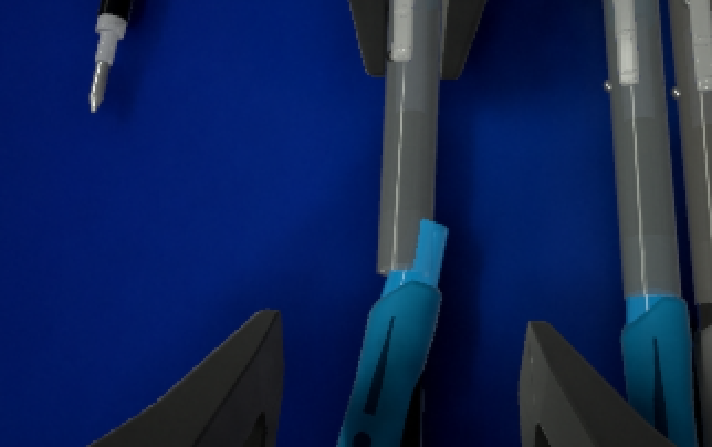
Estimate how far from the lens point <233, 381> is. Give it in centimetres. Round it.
9 cm
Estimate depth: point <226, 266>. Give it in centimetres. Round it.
15 cm
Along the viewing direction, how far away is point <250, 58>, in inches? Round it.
6 in
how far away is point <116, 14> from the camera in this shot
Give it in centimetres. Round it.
15 cm
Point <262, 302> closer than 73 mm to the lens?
no
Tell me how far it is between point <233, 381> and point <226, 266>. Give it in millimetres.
59 mm
